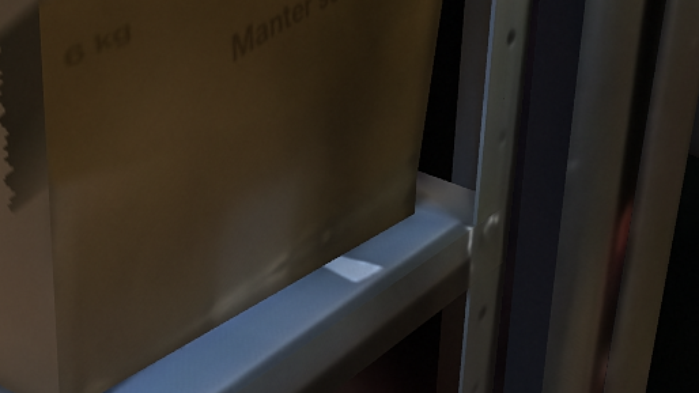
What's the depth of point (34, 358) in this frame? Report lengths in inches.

16.8

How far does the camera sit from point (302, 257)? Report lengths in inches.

20.5

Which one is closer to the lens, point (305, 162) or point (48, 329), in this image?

point (48, 329)

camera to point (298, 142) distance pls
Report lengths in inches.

19.0

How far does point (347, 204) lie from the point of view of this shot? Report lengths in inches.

21.0

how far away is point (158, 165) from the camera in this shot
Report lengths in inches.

16.5

